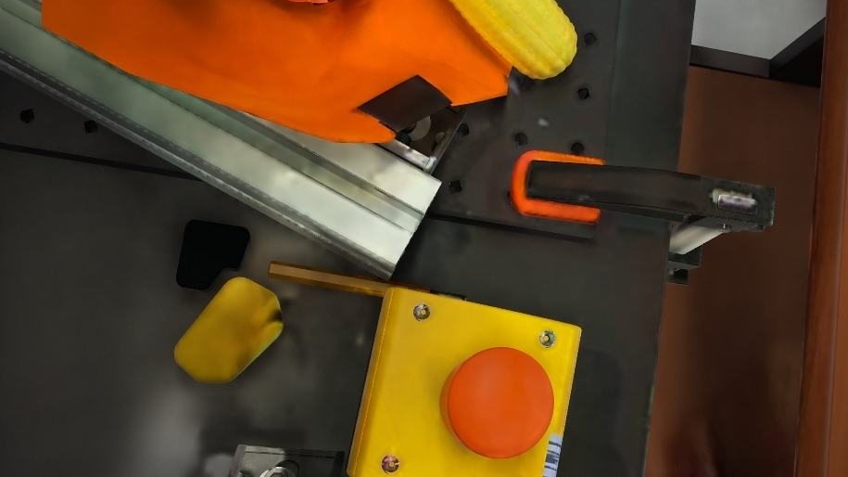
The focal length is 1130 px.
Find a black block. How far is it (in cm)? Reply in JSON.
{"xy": [221, 248], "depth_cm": 45.9}
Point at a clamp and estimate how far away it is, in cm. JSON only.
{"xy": [537, 179], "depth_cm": 46.8}
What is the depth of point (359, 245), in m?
0.427
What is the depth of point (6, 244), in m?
0.460
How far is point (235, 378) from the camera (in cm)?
46.3
